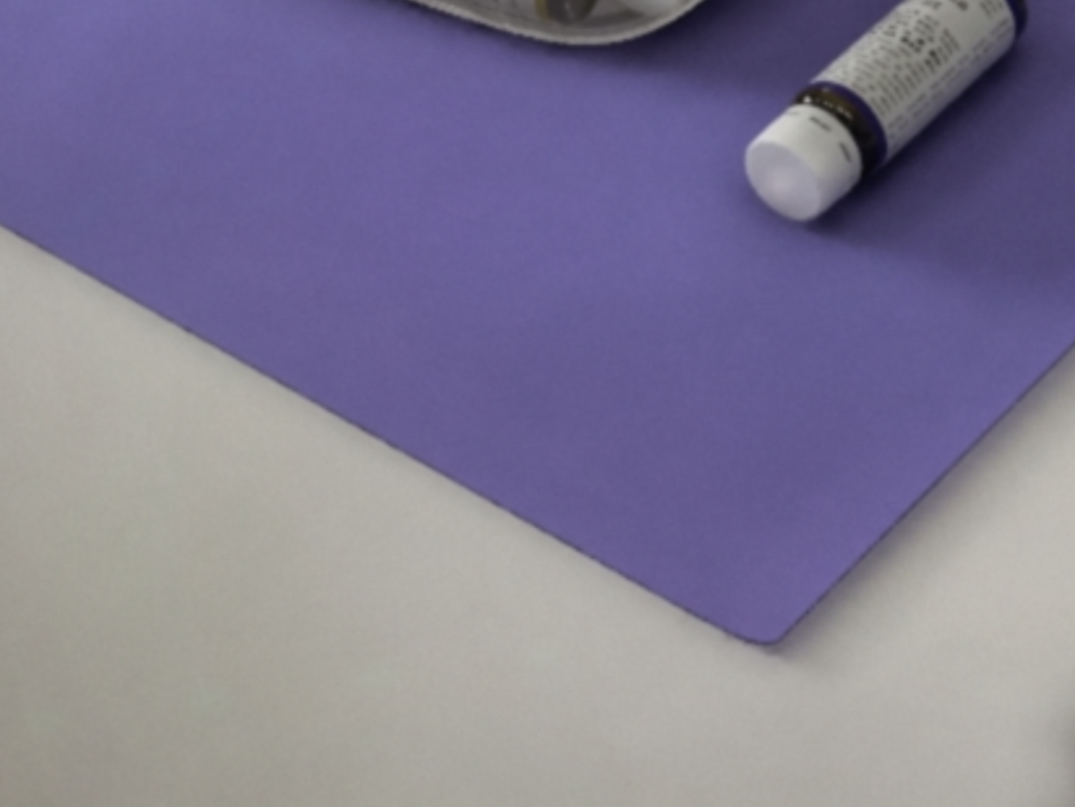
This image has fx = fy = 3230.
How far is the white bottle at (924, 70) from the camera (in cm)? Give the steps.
Real size ~ 2.4 cm
Endpoints: (880, 21), (951, 101)
Apparent size = sqrt((951 - 880)**2 + (101 - 21)**2) = 107 px
Distance from the camera = focal length * real size / apparent size = 3230 * 2.4 / 107 = 72.4 cm
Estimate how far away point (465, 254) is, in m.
0.691
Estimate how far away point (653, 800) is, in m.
0.583
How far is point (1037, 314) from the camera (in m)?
0.676
